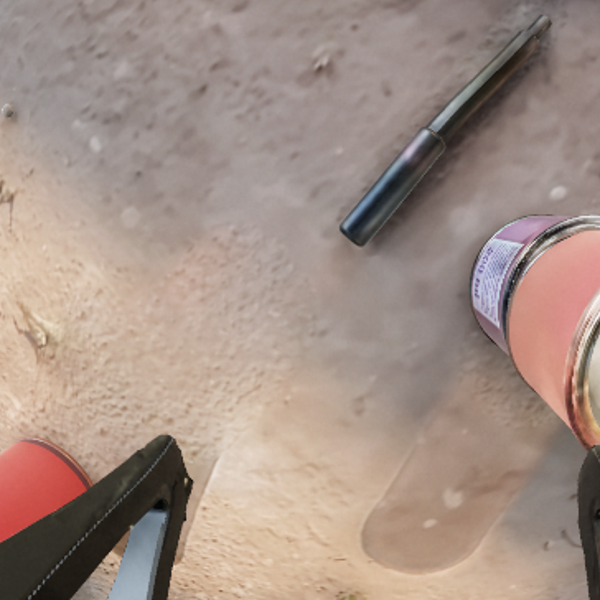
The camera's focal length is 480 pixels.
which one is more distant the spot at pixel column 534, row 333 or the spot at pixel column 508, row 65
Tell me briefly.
It would be the spot at pixel column 508, row 65.
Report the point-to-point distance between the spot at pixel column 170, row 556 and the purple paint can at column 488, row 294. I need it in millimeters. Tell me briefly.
Straight line: 175 mm.
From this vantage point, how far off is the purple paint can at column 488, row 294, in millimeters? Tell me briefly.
Roughly 210 mm.
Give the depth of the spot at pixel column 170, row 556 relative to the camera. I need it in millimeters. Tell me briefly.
Looks like 95 mm.
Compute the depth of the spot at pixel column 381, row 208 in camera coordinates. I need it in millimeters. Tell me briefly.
Looks like 229 mm.
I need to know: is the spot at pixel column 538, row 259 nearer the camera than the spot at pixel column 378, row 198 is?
Yes
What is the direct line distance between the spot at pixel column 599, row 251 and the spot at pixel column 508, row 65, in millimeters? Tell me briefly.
Roughly 128 mm in a straight line.
